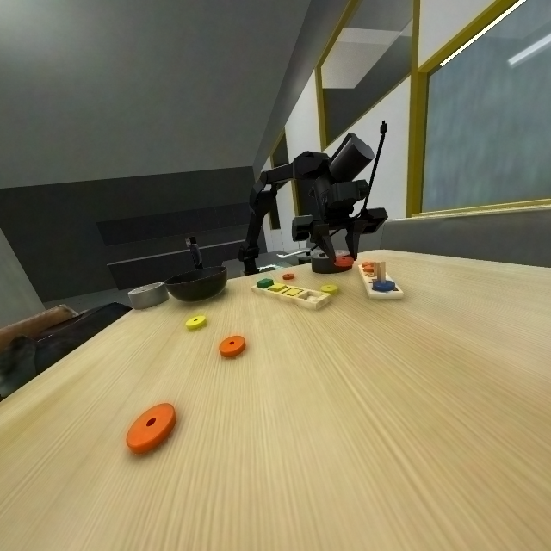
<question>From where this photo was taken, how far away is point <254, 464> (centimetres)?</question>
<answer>12.7</answer>
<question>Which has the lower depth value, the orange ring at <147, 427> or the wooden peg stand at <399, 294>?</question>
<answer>orange ring</answer>
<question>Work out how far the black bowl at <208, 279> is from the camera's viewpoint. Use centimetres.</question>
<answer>44.7</answer>
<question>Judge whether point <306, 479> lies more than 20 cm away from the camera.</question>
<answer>No.</answer>
